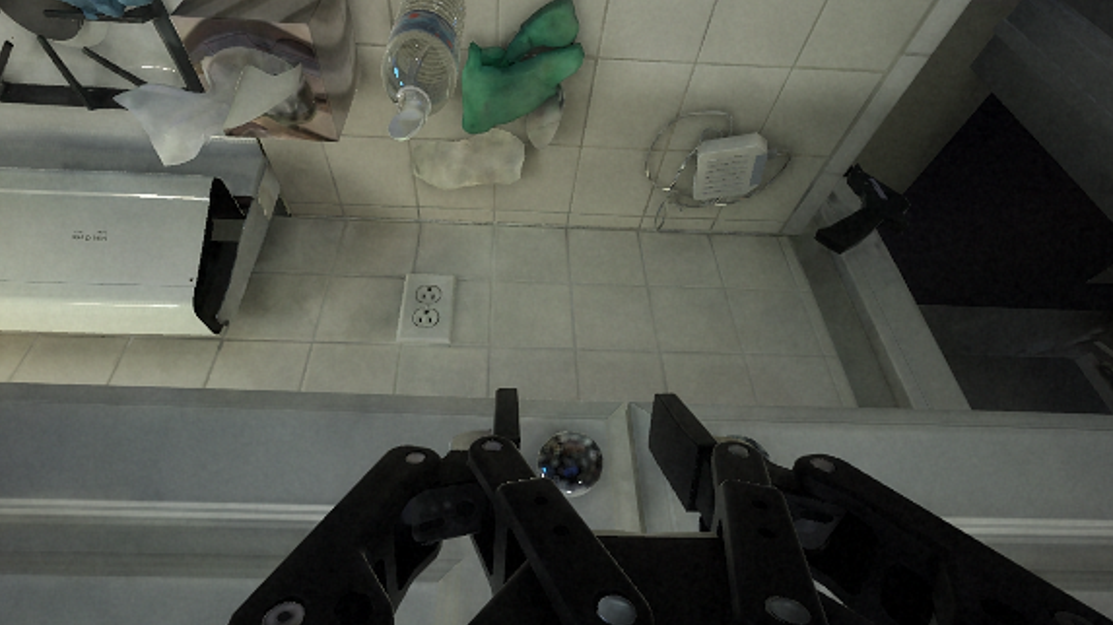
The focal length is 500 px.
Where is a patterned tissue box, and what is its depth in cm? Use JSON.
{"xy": [290, 28], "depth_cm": 40.7}
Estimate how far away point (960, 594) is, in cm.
8.3
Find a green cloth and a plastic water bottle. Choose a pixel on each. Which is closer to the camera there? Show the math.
Green cloth: pixel (496, 90), depth: about 53.9 cm
Plastic water bottle: pixel (418, 70), depth: about 39.8 cm
Compare the depths: 39.8 < 53.9
Closer to the camera: plastic water bottle
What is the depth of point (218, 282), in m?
0.622
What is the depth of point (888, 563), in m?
0.102
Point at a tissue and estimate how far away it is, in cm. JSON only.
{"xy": [193, 113], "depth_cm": 39.0}
